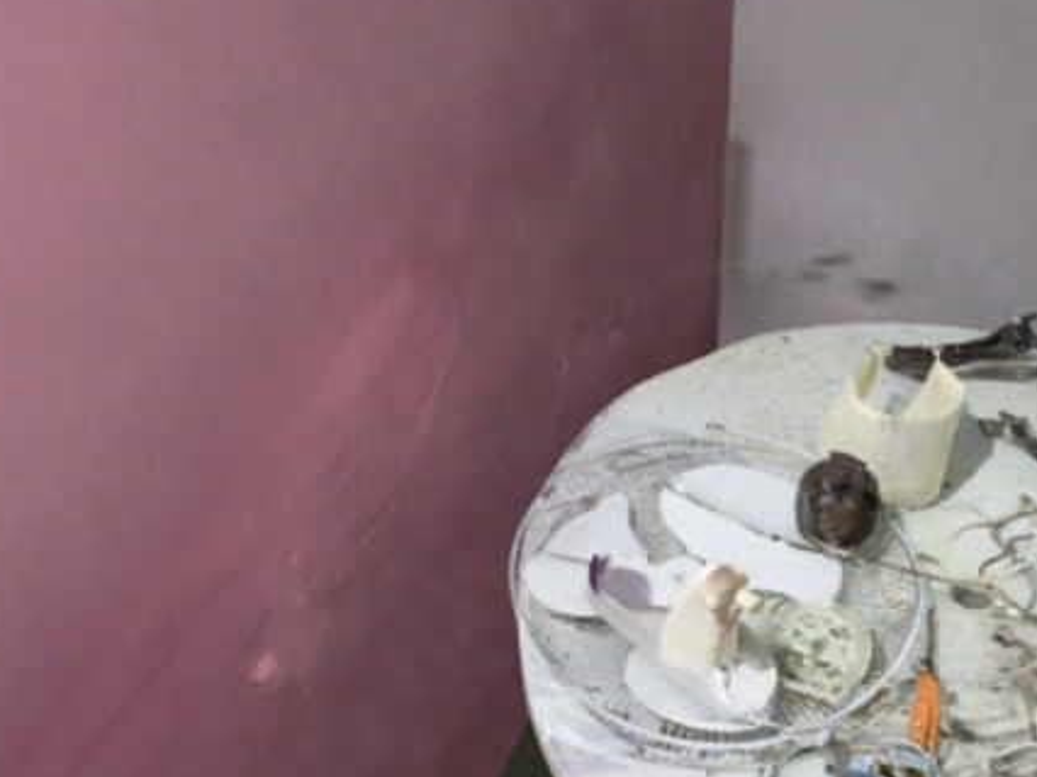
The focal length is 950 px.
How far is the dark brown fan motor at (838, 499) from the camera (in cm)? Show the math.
Actual size ≈ 11.5 cm
Endpoints: (834, 545), (843, 453)
Size in pixels = √((843 - 834)² + (545 - 453)²) = 92 px
Distance = focal length × actual size / size in pixels = 950 × 11.5 / 92 = 118.8 cm
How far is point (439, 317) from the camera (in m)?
1.260
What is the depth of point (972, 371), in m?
1.442
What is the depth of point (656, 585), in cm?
111.2
